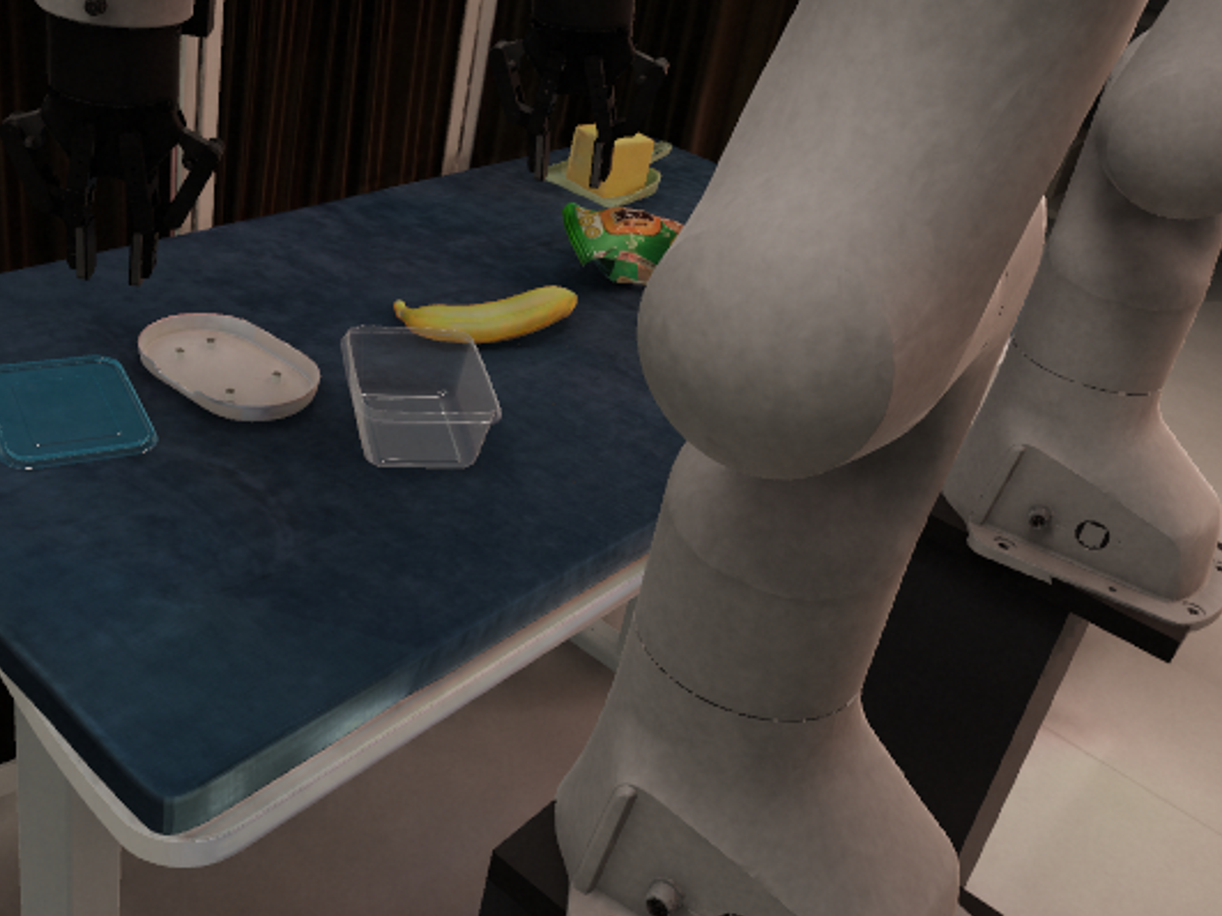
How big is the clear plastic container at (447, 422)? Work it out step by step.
Physical span ≈ 11.2 cm
Opposite edges: (352, 397), (497, 397)
Apparent span = 497 - 352 = 145 px
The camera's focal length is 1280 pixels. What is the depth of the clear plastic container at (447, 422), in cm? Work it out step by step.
Distance from the camera = focal length * physical span / apparent span = 1280 * 11.2 / 145 = 98.9 cm
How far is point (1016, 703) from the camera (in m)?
0.998
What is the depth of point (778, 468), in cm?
43.6
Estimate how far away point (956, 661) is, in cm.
102.3
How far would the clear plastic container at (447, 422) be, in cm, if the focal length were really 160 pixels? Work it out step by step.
Distance from the camera = focal length * physical span / apparent span = 160 * 11.2 / 145 = 12.4 cm
